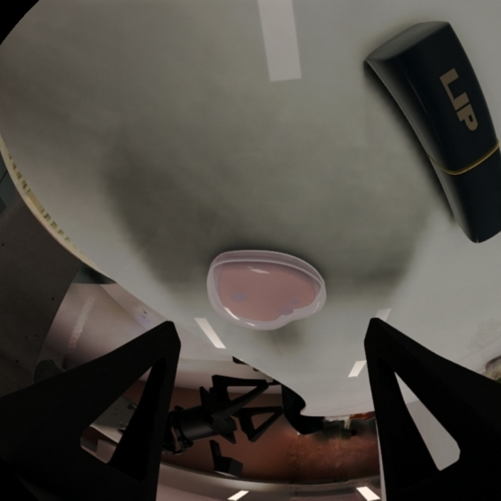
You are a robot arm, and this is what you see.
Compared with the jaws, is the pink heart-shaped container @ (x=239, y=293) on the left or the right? left
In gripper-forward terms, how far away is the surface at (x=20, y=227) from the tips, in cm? 14.7
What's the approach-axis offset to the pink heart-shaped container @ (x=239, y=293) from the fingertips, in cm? 1.5
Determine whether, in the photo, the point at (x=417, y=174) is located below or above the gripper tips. Above
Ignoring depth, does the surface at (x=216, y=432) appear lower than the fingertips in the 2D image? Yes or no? Yes
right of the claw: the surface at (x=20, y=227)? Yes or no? No
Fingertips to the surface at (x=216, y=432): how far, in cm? 31.0
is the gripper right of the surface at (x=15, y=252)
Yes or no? Yes
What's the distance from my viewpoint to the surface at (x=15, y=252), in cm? 20.6
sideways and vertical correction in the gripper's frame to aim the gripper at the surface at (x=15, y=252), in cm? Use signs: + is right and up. -41.1, -2.6
